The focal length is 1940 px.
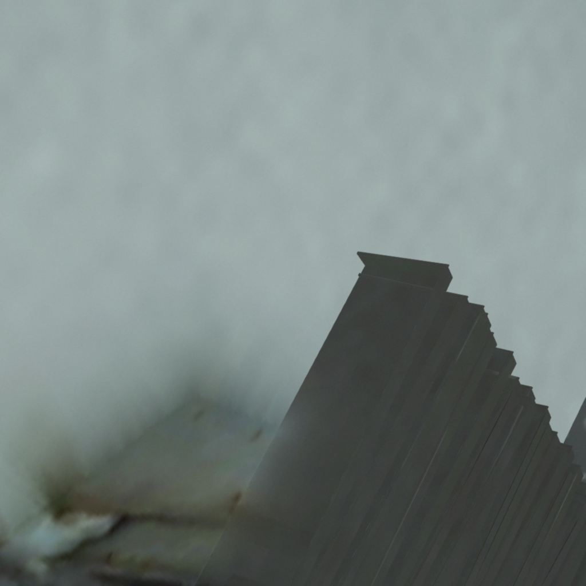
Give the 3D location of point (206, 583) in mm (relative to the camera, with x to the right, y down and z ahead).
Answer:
(-97, 326, 2169)

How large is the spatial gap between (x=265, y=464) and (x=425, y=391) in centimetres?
20.4

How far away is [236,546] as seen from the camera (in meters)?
2.174

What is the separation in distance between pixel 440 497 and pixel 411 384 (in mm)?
135

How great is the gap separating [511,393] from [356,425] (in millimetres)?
202

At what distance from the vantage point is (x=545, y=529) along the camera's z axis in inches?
93.36

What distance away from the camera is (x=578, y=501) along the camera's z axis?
7.930 ft

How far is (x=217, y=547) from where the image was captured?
7.185ft

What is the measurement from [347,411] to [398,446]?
7.3 cm

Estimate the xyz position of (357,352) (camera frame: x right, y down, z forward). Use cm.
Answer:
(7.5, 6.8, 223.0)

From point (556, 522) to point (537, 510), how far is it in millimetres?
63

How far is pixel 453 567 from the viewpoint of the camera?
224.3 cm

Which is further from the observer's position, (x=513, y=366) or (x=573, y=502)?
(x=573, y=502)

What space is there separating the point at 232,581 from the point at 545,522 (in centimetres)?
43.6

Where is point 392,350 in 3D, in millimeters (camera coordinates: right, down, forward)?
(113, 65, 2201)

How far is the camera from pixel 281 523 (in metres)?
2.155

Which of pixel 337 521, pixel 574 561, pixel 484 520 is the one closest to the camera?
pixel 337 521

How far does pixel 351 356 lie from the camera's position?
2232 mm

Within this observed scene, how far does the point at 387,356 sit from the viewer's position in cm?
220.0

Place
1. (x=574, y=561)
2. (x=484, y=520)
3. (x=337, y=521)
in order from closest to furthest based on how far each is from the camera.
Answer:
(x=337, y=521) → (x=484, y=520) → (x=574, y=561)

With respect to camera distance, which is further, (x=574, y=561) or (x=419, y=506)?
(x=574, y=561)

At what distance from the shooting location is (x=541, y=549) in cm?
236.6

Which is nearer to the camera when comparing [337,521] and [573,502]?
[337,521]
